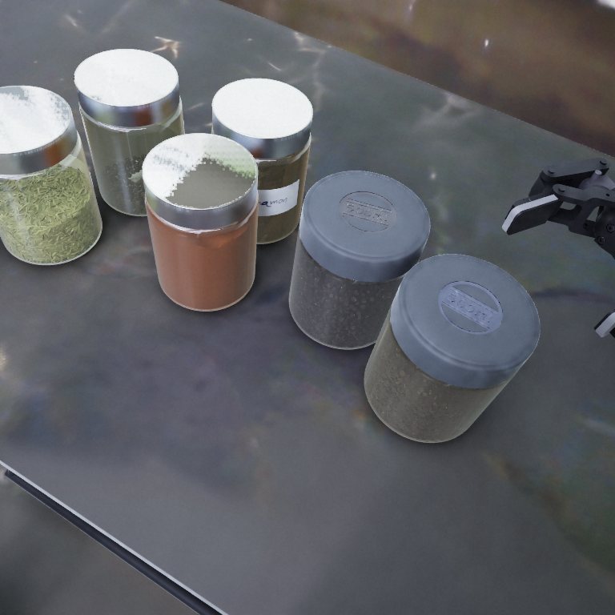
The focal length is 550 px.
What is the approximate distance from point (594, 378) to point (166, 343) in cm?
34.5

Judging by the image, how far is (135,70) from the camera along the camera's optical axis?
42.8cm

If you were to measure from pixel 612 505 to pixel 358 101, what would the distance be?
0.484m

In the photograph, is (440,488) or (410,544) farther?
(440,488)

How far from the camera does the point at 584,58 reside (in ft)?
2.009

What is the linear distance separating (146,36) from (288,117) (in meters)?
0.366

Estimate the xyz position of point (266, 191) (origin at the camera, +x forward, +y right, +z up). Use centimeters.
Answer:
(43.6, -3.3, 9.2)

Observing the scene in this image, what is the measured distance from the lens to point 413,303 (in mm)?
329

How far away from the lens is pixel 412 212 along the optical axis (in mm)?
375

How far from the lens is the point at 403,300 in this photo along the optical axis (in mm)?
330

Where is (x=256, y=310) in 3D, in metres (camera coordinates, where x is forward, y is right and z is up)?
(0.447, -0.042, -0.002)

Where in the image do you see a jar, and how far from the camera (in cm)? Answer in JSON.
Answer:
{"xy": [436, 420], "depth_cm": 36.1}

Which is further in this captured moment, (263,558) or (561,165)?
(561,165)

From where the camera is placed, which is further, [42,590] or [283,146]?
[42,590]

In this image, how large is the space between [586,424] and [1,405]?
16.87 inches

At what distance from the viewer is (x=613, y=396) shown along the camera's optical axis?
0.437m

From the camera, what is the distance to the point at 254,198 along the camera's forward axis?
0.377 m

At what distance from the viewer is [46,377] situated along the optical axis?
392 millimetres
